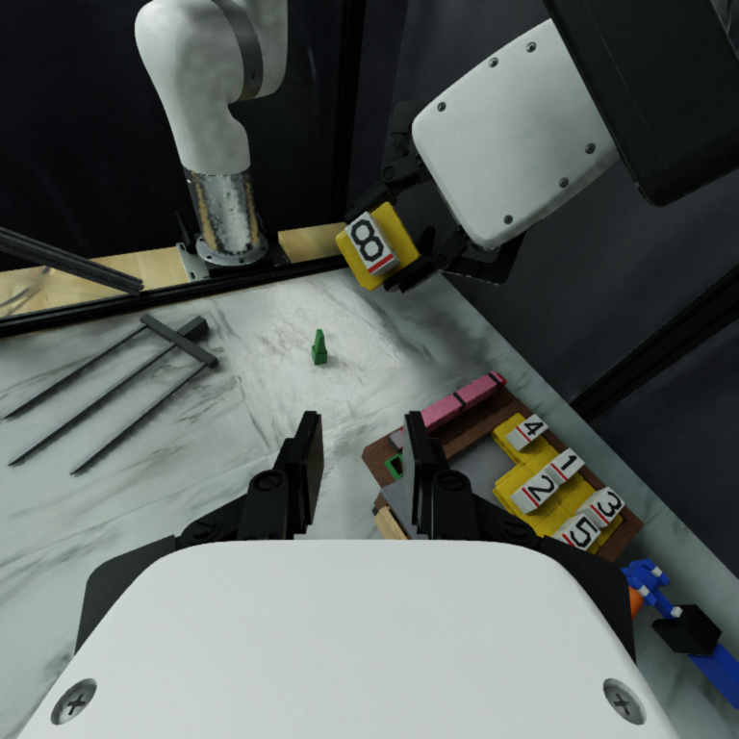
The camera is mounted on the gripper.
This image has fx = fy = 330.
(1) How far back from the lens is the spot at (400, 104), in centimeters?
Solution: 23.2
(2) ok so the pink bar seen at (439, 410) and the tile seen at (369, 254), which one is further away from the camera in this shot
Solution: pink bar
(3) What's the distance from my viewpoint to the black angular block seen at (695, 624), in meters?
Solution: 0.237
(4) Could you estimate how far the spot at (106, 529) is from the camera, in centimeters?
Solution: 34.1
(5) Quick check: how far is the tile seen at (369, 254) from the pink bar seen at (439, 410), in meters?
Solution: 0.192
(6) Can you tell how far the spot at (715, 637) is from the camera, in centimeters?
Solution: 23.4
